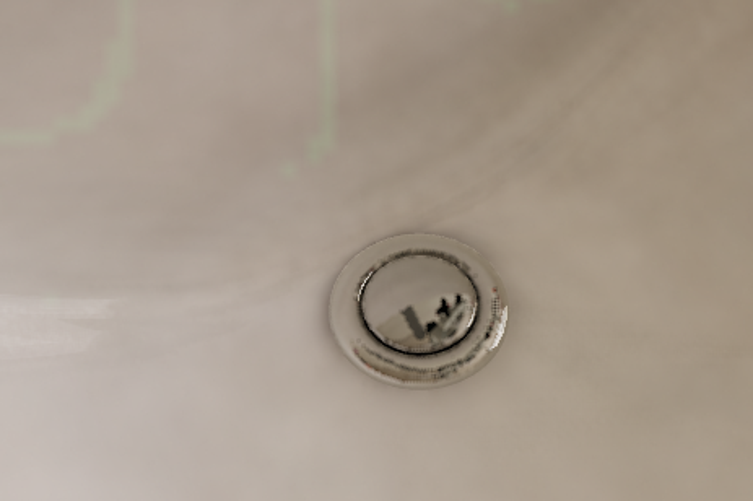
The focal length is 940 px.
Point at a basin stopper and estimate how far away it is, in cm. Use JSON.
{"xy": [404, 313], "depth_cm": 27.3}
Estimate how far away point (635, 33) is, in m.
0.29
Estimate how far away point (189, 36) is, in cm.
22.7
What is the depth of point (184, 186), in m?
0.26
